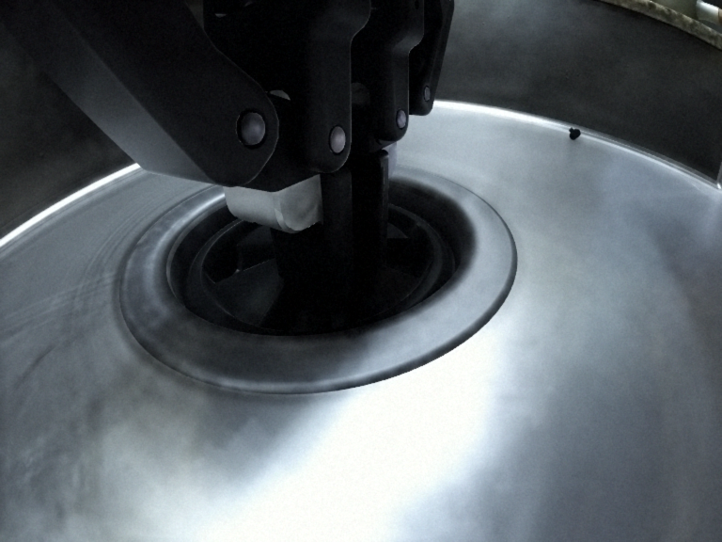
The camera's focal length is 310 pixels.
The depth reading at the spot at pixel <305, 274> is 7.7 centimeters.
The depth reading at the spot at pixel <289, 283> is 8.2 centimeters.
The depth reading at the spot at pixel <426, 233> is 9.8 centimeters.
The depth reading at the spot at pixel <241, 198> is 5.5 centimeters.
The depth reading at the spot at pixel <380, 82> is 6.1 centimeters.
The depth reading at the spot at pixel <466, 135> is 17.2 centimeters.
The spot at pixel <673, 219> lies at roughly 8.7 centimeters from the camera.
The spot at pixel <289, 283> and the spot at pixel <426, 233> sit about 4.6 centimeters from each other.
